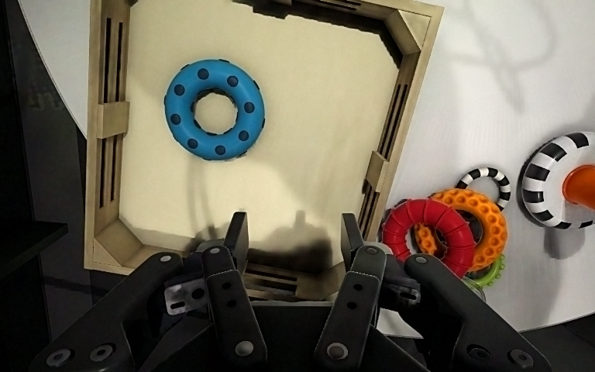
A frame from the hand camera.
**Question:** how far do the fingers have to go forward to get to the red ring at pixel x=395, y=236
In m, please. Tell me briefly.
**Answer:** 0.150 m.

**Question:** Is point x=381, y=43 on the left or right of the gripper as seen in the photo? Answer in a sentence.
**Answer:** It's right for point x=381, y=43.

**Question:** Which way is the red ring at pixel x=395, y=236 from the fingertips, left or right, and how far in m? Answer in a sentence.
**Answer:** That's 0.107 m to the right.

